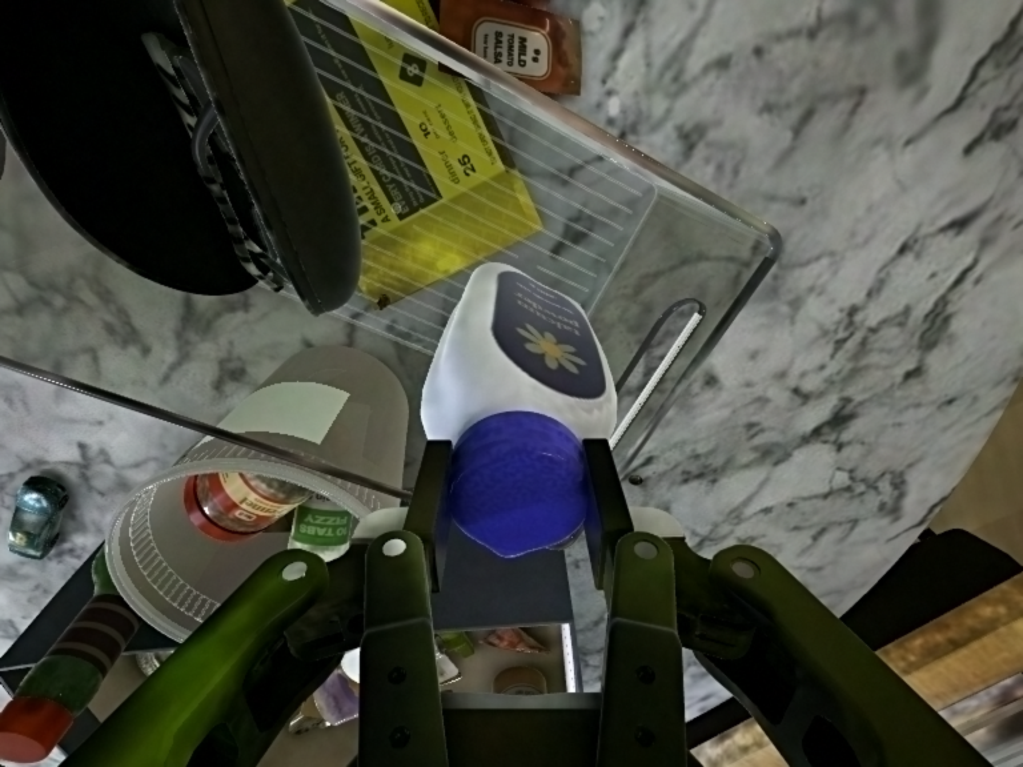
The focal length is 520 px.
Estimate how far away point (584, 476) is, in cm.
13.5
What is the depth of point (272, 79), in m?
0.15
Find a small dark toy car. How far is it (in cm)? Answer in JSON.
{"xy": [37, 509], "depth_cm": 35.1}
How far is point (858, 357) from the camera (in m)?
0.33
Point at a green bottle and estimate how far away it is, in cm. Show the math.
Position in the image: (85, 654)
Edges: (68, 626), (118, 656)
Size in the image = sqrt((118 - 68)^2 + (656 - 626)^2) = 58 px
Real size ≈ 2.5 cm
Depth = focal length * real size / size in the image = 520 * 2.5 / 58 = 22.4 cm
